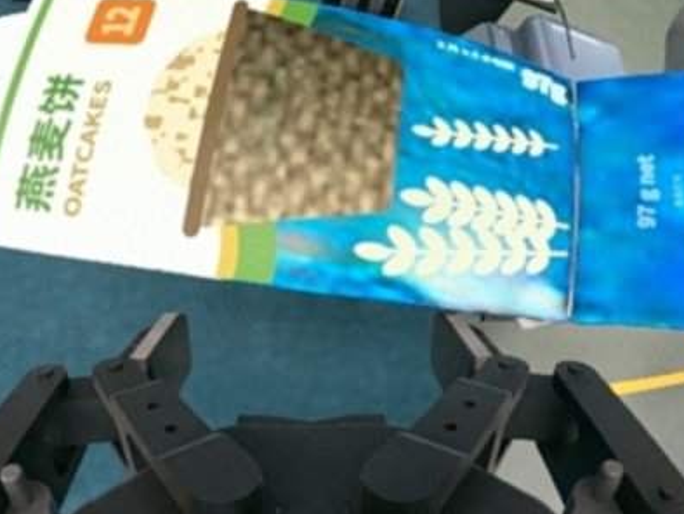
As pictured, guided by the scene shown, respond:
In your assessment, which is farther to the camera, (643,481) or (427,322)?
(427,322)

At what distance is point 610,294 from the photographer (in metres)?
0.134

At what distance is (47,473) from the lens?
0.073 meters

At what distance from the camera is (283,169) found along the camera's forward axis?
0.126 m

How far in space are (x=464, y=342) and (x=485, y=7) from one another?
71.4 centimetres

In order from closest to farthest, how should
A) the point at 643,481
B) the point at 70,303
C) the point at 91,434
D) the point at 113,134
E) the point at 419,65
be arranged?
1. the point at 643,481
2. the point at 91,434
3. the point at 113,134
4. the point at 419,65
5. the point at 70,303

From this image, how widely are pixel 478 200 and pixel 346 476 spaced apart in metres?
0.099

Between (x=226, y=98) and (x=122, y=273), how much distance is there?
0.351m

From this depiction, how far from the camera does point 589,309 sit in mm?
138

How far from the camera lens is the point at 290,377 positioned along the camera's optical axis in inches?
16.97

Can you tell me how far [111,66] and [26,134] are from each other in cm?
3.5

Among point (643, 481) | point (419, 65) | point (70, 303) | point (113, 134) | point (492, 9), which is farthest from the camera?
point (492, 9)

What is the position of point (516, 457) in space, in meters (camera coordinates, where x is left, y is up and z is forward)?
(-0.576, -0.647, 1.249)

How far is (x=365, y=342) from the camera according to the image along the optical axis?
0.452 meters

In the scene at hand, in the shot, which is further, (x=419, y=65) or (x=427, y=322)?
(x=427, y=322)

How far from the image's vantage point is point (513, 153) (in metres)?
0.142

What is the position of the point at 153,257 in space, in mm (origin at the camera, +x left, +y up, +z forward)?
(54, 0, 117)

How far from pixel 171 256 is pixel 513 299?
10.8 cm

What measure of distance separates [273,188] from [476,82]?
81 mm

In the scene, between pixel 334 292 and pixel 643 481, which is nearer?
pixel 643 481

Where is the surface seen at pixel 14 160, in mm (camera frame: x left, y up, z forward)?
(103, 31, 109)

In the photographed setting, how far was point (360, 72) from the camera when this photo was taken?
0.133 m

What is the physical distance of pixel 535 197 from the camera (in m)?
0.143
